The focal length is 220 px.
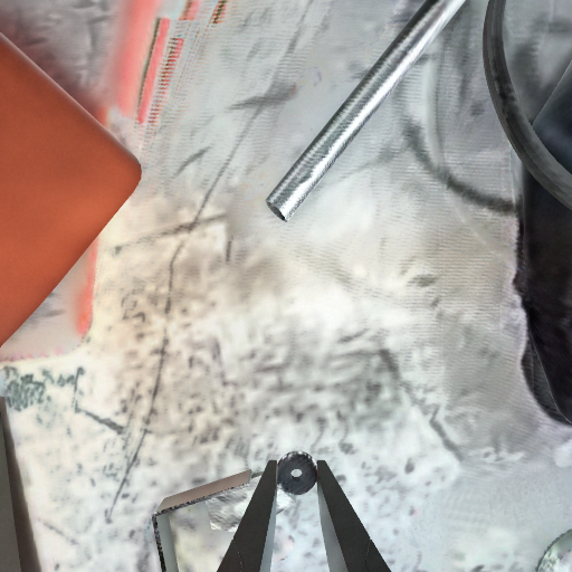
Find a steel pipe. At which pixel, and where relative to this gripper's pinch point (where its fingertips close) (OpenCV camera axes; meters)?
(294,189), offset (0.002, -0.152, 0.038)

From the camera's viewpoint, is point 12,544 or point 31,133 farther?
point 12,544

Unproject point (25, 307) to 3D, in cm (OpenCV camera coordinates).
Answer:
(-19.3, 1.6, 16.0)

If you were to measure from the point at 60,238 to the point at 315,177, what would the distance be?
179 millimetres

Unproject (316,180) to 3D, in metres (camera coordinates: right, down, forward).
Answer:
(0.021, -0.072, 0.149)

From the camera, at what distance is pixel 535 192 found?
0.475 ft

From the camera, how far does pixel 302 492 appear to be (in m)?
0.104

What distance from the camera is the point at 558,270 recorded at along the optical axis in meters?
0.137

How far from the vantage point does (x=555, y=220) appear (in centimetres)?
13.5

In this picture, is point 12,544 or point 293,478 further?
point 12,544

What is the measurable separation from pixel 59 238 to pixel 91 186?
4.3 cm

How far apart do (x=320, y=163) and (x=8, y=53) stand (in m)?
0.151

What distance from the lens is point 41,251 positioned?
0.144 meters

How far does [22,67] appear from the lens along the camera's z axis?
9.7 centimetres

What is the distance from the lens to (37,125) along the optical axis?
10.6 centimetres

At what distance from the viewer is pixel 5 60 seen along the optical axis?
90mm

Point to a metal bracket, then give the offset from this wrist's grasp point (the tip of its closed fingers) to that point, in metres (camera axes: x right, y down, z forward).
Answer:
(226, 508), offset (-0.046, 0.067, 0.046)

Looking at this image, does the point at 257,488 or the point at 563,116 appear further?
the point at 563,116

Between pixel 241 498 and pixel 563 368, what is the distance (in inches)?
8.89

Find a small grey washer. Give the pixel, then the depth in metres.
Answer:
[307,460], 0.101 metres
